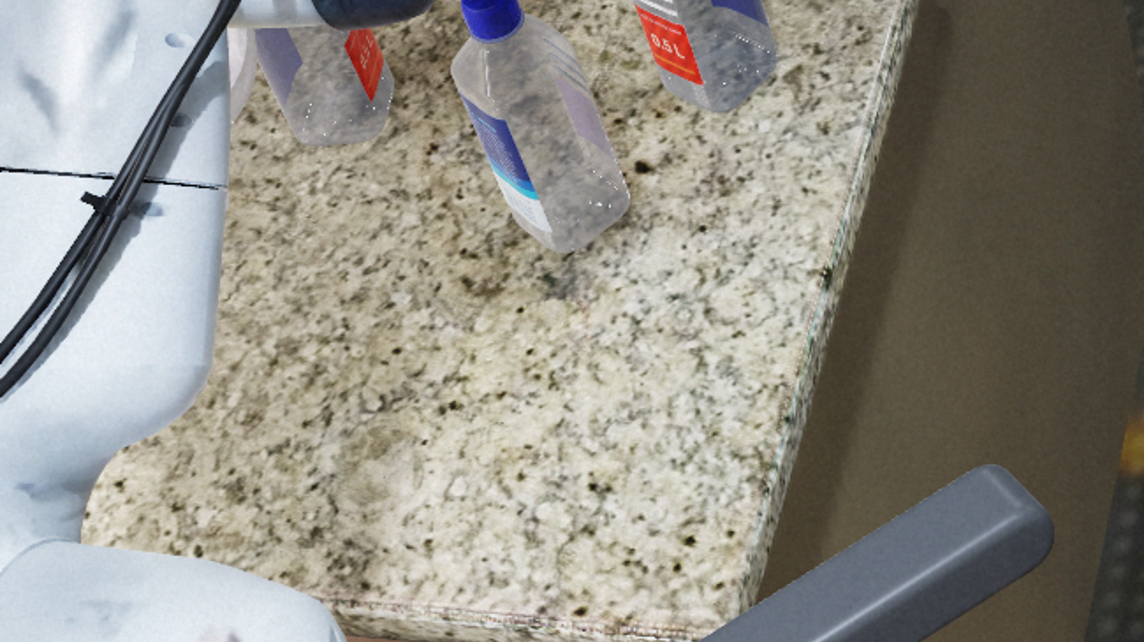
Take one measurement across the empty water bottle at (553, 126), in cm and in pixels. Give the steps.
Actual size ~ 7.2 cm
Endpoints: (485, 156), (598, 107)
Size in the image = sqrt((598 - 485)**2 + (156 - 107)**2) = 123 px
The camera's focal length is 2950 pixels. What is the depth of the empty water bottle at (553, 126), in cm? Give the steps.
Depth = focal length * actual size / size in the image = 2950 * 7.2 / 123 = 172.7 cm
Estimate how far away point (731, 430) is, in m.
1.607
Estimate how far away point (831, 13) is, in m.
1.795
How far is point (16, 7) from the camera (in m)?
1.080
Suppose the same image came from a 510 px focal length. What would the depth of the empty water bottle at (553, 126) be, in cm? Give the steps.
Depth = focal length * actual size / size in the image = 510 * 7.2 / 123 = 29.9 cm
